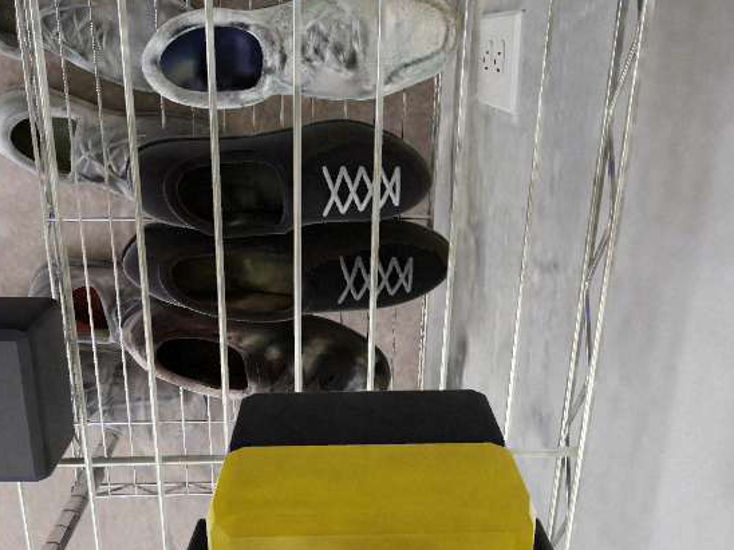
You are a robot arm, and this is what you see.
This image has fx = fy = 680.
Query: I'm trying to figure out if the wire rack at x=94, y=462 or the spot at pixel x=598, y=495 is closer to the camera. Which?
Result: Should be the wire rack at x=94, y=462.
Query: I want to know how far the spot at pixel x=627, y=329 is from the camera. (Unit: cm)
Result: I'd estimate 34.8 cm.
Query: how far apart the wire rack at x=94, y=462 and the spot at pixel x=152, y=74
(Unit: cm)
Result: Estimated: 36.3 cm.
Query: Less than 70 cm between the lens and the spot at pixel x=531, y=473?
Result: Yes.
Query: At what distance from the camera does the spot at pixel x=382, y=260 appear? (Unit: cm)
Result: About 64.1 cm.
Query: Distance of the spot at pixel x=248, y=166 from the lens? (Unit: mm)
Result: 647 mm from the camera.
